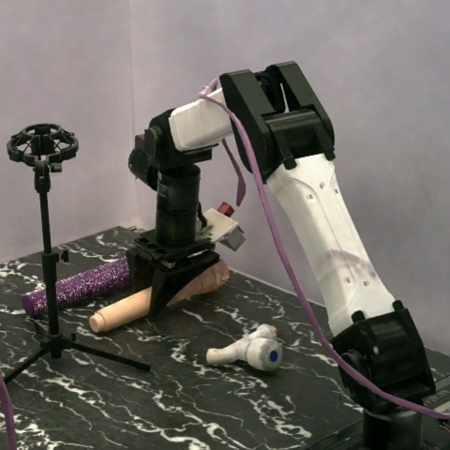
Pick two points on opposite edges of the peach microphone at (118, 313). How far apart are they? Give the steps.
Real span ~ 9.2 cm
Endpoints: (91, 326), (149, 300)
Apparent span = sqrt((149 - 91)**2 + (326 - 300)**2) = 64 px
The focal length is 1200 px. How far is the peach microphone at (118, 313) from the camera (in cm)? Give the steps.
Distance = focal length * real span / apparent span = 1200 * 9.2 / 64 = 172.5 cm
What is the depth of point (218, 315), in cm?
167.1
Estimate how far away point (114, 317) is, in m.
1.634
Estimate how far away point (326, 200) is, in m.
1.309
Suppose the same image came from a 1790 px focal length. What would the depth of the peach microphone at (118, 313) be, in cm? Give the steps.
Distance = focal length * real span / apparent span = 1790 * 9.2 / 64 = 257.3 cm
